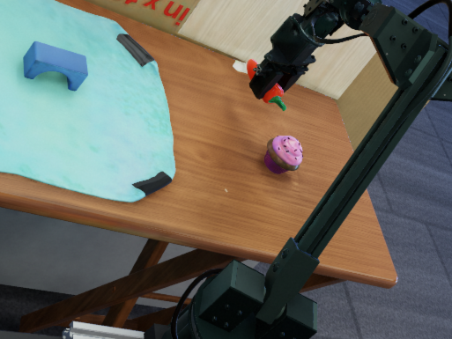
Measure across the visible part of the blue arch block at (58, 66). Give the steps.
True size ≈ 6.9 cm
Edge pixels: (23, 57), (87, 75)
Size in pixels = √((87 − 23)² + (75 − 57)²) = 66 px
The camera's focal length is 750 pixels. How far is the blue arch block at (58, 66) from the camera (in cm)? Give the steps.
Distance from the camera = focal length × true size / size in pixels = 750 × 6.9 / 66 = 78.4 cm
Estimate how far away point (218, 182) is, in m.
0.88
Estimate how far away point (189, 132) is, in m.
0.91
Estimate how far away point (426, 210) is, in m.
2.62
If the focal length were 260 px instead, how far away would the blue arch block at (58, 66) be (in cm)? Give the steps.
Distance from the camera = focal length × true size / size in pixels = 260 × 6.9 / 66 = 27.2 cm
